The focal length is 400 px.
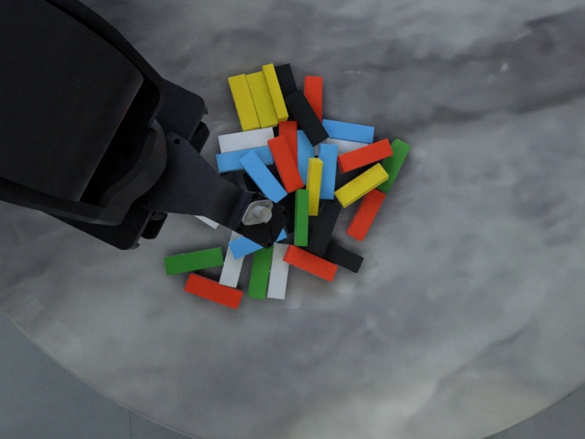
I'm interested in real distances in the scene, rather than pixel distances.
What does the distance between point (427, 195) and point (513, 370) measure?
20.2 centimetres

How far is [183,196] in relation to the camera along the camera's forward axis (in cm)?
23.0

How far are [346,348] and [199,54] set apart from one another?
0.32 meters

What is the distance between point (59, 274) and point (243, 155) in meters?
0.20

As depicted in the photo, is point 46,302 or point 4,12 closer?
point 4,12

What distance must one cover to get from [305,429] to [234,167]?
0.848 ft

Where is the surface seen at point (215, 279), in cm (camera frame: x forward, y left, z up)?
(37.1, 7.3, -5.6)

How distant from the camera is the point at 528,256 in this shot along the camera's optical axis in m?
0.41

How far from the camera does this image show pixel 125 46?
155 mm

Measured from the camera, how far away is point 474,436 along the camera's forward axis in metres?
0.40

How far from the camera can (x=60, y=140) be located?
13.7 cm

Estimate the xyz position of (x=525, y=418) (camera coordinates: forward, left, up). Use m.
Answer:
(0.410, -0.242, -0.207)

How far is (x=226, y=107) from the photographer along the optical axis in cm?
37.5

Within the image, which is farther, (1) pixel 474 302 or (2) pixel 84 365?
(1) pixel 474 302

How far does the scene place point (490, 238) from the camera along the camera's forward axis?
1.341 ft

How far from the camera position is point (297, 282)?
0.38m

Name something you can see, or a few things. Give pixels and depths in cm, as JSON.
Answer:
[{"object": "yellow block", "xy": [313, 168], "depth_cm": 35.2}, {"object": "blue block", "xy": [262, 179], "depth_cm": 35.7}, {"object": "red block", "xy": [212, 290], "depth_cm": 36.0}, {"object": "white block", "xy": [254, 139], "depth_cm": 36.7}]

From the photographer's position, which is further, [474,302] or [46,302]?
[474,302]
